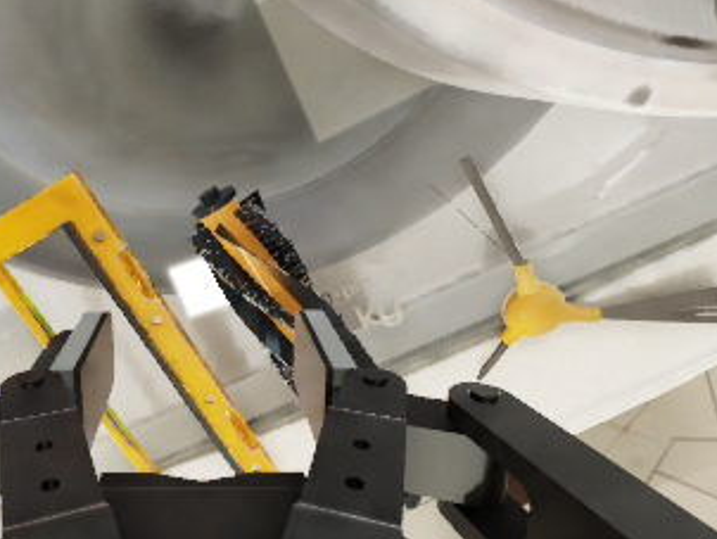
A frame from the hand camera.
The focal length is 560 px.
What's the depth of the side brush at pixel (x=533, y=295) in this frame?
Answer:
Estimated at 28.0 cm.
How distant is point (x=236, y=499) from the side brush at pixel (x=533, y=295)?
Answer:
Straight line: 22.1 cm.
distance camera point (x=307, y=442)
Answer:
29.0 cm.
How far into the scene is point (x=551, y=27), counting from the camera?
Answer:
It's roughly 15.4 cm from the lens.
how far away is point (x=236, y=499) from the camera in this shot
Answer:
7.8 cm or so.
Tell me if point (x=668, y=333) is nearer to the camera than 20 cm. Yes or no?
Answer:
No.
